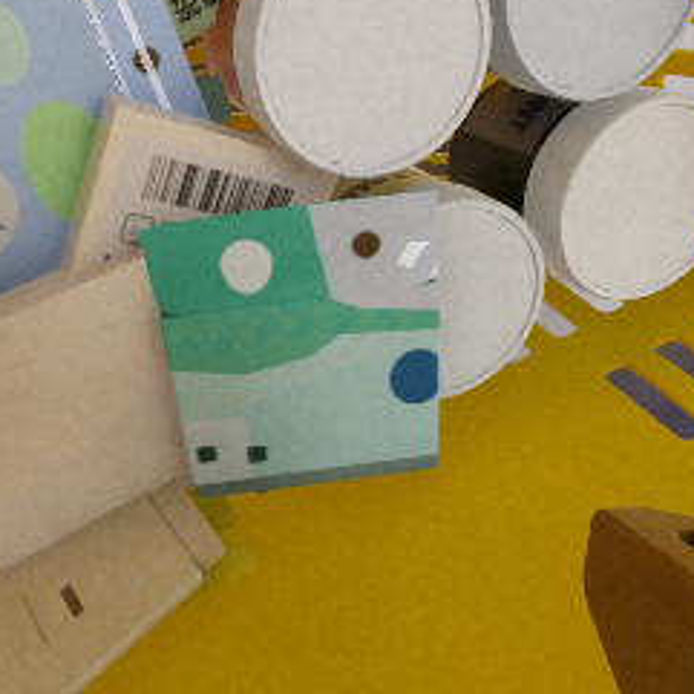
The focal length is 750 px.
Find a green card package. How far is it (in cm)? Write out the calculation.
Location: (306, 349)
Opposite edges: (167, 362), (440, 328)
Size in pixels = √((440 - 167)² + (362 - 328)²) = 275 px
Real size ≈ 6.2 cm
Distance from the camera = focal length · real size / size in pixels = 750 · 6.2 / 275 = 16.9 cm
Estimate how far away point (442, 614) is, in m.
0.16
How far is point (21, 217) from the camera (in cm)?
17.0
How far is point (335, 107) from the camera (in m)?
0.16
